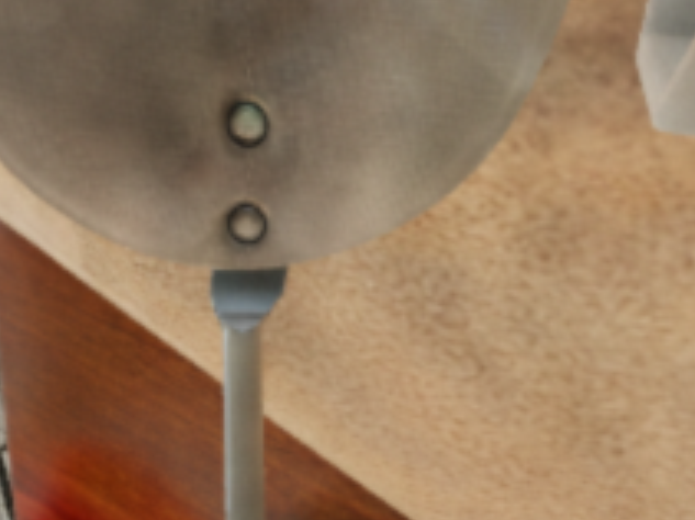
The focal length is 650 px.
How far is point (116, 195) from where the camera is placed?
71mm

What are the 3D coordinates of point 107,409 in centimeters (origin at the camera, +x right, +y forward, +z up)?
(-11.8, 30.4, -7.5)

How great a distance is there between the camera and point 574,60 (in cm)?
14.9

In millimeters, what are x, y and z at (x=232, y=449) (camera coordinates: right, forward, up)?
(-14, 75, -23)

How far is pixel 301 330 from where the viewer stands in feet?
0.732

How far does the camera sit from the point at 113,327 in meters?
0.274

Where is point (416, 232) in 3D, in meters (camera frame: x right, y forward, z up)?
(0.019, 0.189, 0.006)

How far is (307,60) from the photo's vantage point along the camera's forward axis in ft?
0.226

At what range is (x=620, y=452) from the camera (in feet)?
0.637

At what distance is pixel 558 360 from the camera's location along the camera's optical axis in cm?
18.6

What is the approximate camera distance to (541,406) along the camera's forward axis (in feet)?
0.638

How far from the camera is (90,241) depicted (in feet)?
0.791
